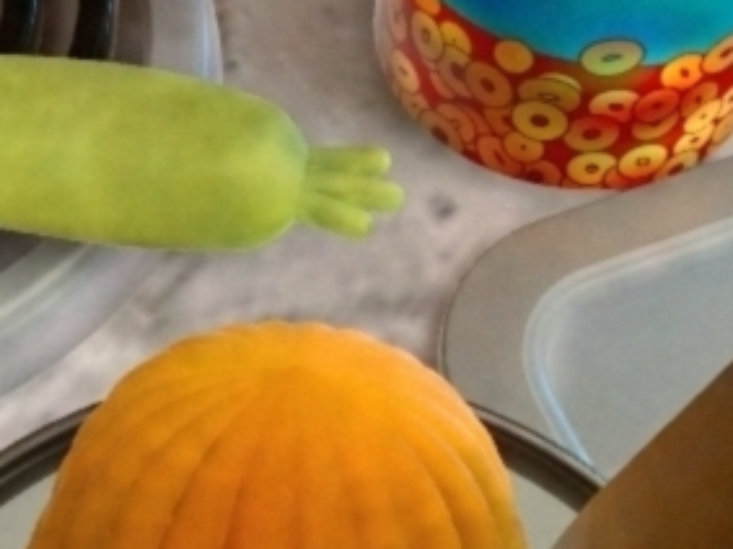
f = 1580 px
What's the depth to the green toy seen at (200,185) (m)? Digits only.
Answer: 0.201
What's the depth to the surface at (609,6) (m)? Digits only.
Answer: 0.210
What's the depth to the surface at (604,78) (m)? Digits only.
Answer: 0.222
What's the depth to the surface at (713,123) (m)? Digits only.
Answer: 0.240
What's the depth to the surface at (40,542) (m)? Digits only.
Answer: 0.084
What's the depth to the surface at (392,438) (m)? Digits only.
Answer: 0.078
